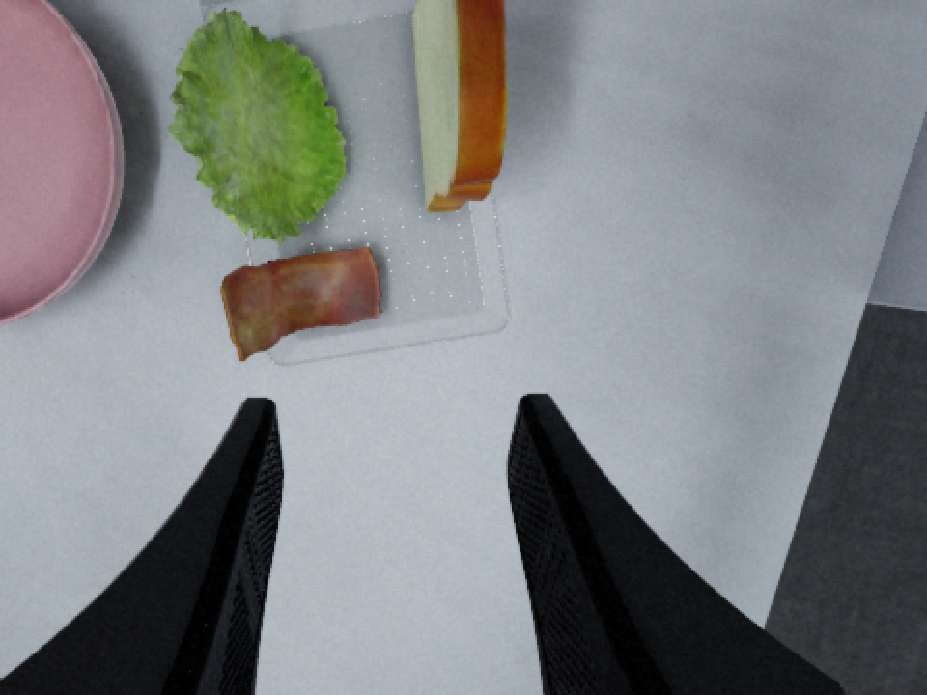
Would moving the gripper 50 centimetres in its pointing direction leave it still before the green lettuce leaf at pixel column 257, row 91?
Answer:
no
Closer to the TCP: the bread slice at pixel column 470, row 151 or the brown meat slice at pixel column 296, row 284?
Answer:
the bread slice
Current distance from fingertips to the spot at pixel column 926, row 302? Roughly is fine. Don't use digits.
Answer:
thirty-six centimetres
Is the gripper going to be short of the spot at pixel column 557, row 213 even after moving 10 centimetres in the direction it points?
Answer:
yes
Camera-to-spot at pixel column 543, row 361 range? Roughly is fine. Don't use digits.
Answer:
forty centimetres
